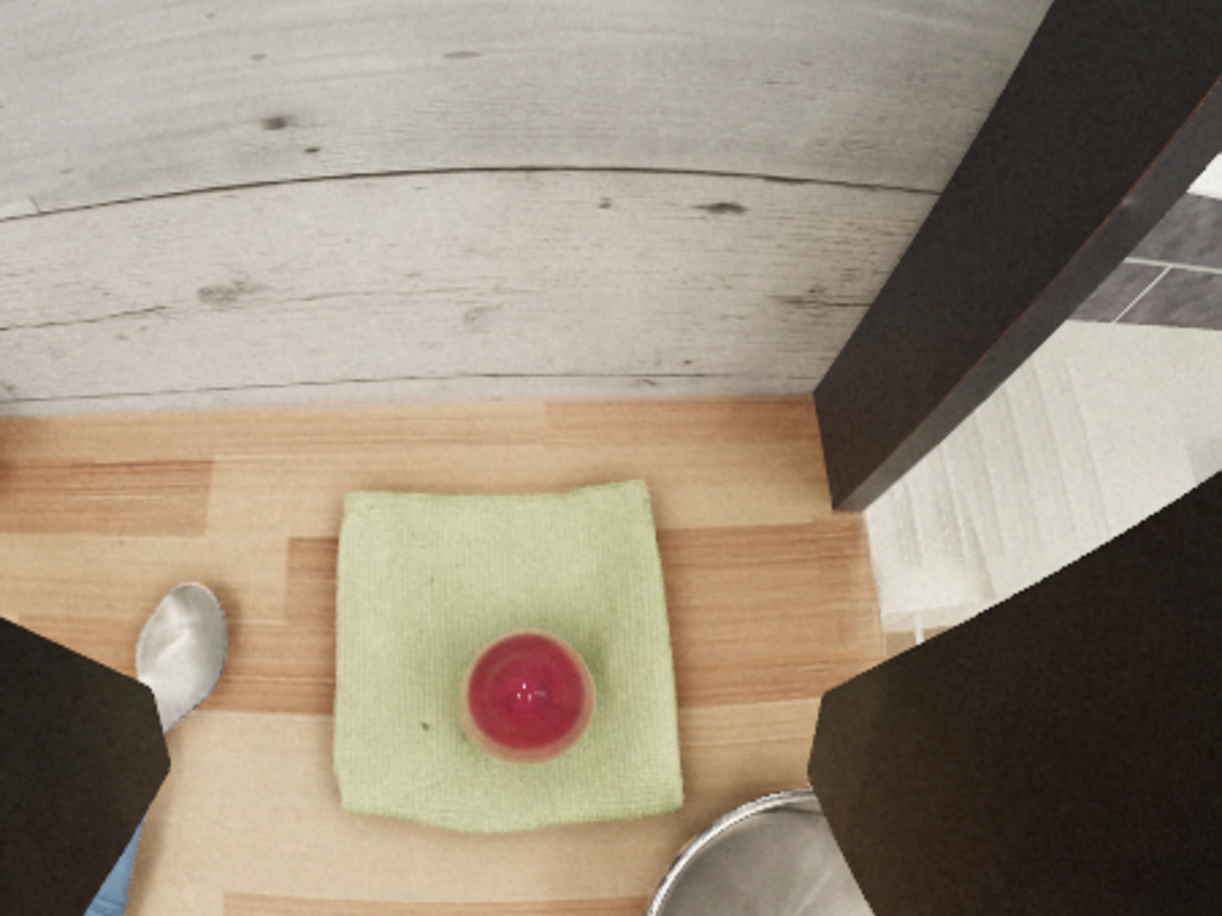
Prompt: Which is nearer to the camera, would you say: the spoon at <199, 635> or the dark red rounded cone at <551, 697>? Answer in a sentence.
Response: Checking the spoon at <199, 635> against the dark red rounded cone at <551, 697>, the one with less depth is the dark red rounded cone.

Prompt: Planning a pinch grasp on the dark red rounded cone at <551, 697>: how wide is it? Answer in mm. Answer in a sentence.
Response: The estimated width of the dark red rounded cone at <551, 697> is 40 mm.

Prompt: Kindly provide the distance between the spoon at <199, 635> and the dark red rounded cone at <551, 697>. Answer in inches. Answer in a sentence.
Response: Going straight from the spoon at <199, 635> to the dark red rounded cone at <551, 697> covers 5.0 in.

